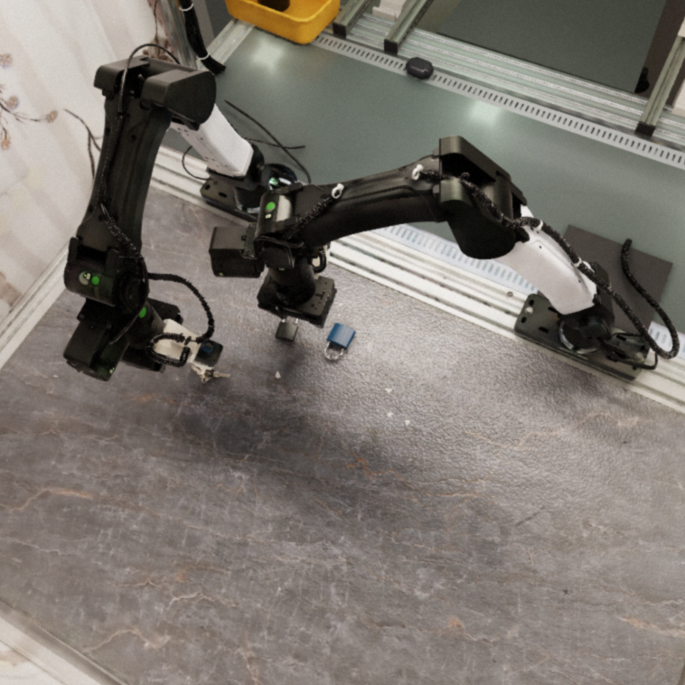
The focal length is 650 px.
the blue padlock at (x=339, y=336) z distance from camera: 106.0 centimetres
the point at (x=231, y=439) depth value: 100.8 centimetres
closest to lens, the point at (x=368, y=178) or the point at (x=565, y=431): the point at (x=368, y=178)
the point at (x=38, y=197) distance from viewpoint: 113.9 centimetres
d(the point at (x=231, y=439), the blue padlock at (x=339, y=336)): 23.7 centimetres
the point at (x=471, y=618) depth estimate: 88.1 centimetres
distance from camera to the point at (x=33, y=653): 90.4 centimetres
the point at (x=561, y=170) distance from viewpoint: 119.6 centimetres
